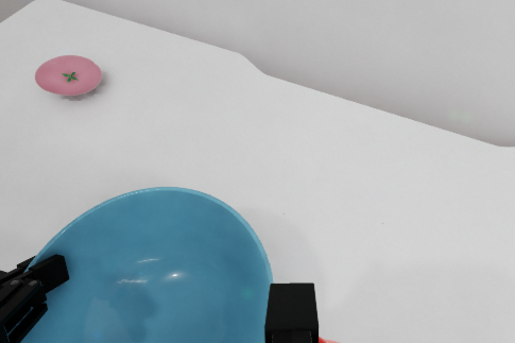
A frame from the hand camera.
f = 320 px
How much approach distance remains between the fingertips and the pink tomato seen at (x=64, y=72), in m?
0.32m.
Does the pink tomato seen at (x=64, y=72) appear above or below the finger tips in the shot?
Above.
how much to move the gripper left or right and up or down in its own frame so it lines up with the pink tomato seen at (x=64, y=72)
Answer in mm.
280mm left, 86mm up.
